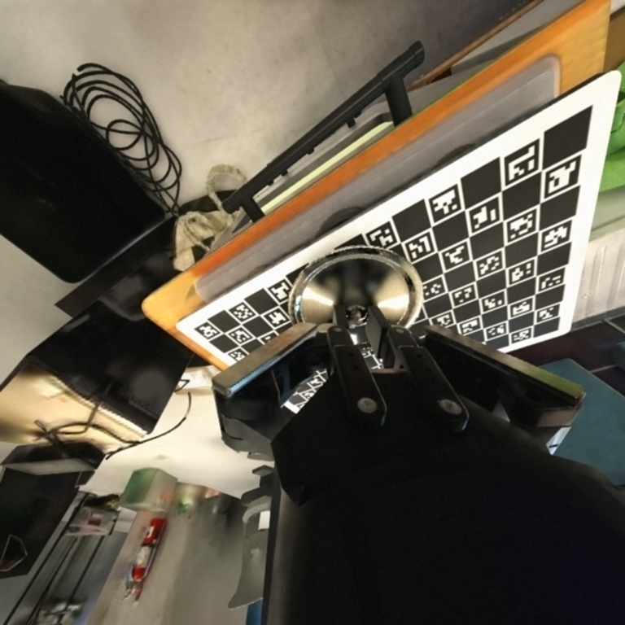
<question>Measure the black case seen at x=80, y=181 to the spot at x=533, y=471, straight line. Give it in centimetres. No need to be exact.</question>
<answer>81 cm</answer>
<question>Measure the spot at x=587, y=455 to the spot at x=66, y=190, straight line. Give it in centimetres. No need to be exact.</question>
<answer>94 cm</answer>
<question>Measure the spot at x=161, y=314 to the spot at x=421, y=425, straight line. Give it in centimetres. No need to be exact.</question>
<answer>27 cm</answer>
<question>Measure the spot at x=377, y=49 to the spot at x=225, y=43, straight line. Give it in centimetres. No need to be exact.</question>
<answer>34 cm</answer>
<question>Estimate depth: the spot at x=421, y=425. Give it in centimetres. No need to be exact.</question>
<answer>7 cm</answer>
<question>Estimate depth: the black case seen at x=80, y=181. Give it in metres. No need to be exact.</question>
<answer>0.52 m</answer>
